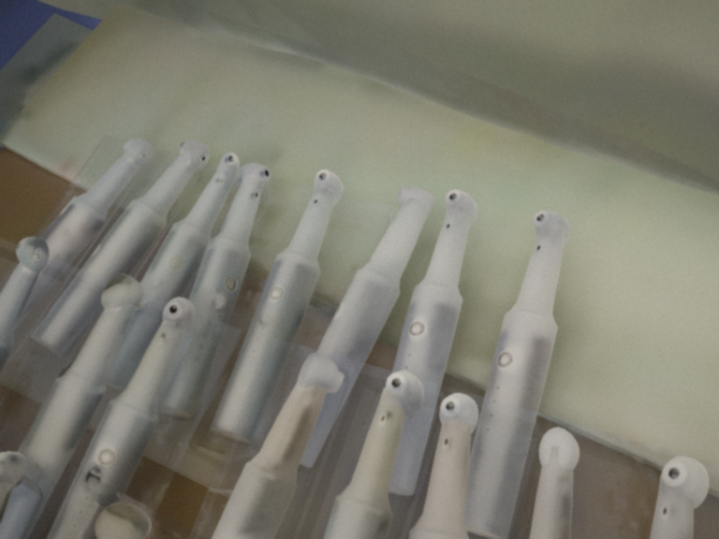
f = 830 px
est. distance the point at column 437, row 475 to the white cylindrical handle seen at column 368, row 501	3.8 cm.
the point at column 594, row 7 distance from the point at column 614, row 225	16.2 cm.
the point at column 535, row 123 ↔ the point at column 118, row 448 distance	34.8 cm.
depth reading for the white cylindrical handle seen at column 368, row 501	42.7 cm.
